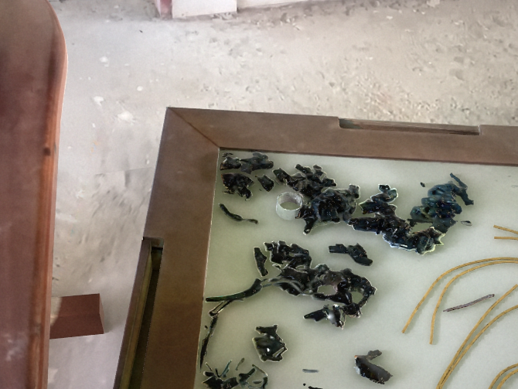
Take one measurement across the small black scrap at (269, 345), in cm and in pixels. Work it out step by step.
True size: about 4.5 cm
Edges: (262, 326), (276, 361)
Size in the image = sqrt((276 - 262)^2 + (361 - 326)^2) = 38 px
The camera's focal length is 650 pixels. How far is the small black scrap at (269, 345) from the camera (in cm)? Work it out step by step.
Distance from the camera = focal length * true size / size in the image = 650 * 4.5 / 38 = 77.0 cm
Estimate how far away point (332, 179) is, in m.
0.933
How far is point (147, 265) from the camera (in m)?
0.863
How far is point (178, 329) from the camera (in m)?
0.776
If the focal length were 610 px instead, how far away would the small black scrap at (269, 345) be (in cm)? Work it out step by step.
Distance from the camera = focal length * true size / size in the image = 610 * 4.5 / 38 = 72.2 cm
